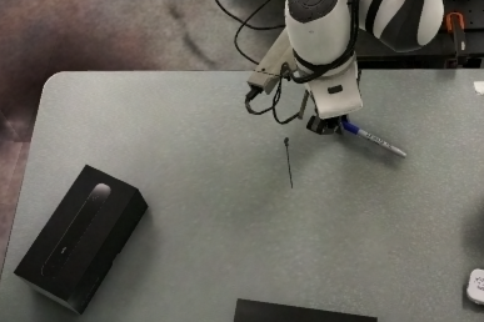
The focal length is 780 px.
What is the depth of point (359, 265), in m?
1.200
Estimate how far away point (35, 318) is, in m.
1.210
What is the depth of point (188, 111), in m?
1.370
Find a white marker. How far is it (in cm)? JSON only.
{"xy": [374, 139], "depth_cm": 127.5}
